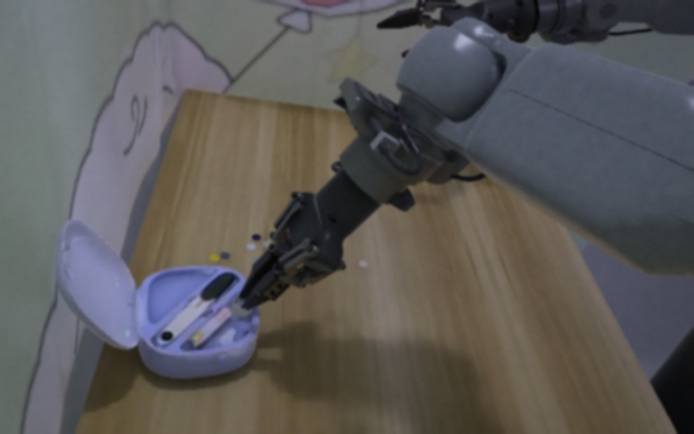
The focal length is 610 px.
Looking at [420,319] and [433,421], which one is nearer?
[433,421]

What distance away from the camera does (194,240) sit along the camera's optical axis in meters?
0.744

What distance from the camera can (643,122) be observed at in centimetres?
32.8

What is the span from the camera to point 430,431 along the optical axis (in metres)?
0.595

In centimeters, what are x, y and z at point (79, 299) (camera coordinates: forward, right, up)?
(52.6, -23.2, -7.1)

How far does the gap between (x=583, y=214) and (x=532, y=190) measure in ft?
0.129

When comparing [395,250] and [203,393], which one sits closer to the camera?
[203,393]

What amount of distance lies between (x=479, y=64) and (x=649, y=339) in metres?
1.719

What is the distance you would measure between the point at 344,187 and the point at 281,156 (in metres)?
0.421

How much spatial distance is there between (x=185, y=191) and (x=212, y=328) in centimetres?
28.0

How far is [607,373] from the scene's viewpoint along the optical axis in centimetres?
70.1

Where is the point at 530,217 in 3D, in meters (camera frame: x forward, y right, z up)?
(0.924, 0.280, -0.001)

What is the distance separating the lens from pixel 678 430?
72.7cm

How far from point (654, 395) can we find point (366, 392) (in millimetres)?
338

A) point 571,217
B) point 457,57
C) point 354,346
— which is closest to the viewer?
point 571,217

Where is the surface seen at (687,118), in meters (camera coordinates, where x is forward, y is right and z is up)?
(0.312, 0.176, 0.051)

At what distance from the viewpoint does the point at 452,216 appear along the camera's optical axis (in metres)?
0.888

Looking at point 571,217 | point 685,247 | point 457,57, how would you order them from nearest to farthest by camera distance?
point 685,247 → point 571,217 → point 457,57

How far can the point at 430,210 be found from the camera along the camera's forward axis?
0.888 metres

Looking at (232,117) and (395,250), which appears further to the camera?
(232,117)

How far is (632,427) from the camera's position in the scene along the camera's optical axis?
646mm

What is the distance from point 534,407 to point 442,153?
0.307 m

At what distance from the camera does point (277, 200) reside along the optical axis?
0.839 m
